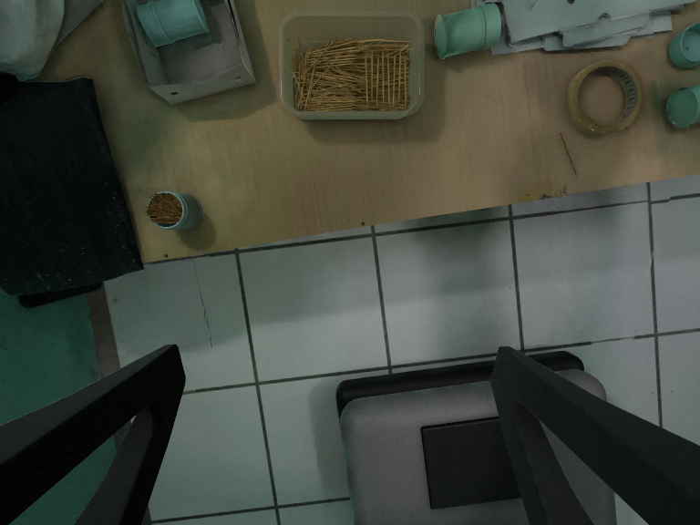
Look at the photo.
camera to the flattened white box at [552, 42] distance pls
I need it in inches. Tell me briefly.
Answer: The depth is 20.0 in.
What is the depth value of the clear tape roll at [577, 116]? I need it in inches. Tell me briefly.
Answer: I'd estimate 20.0 in.
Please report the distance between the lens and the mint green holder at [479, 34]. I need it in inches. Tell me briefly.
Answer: 18.5 in or so.
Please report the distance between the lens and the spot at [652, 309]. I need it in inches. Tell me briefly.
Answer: It's about 33.2 in away.
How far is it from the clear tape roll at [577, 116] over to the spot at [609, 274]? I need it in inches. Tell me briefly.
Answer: Roughly 18.5 in in a straight line.
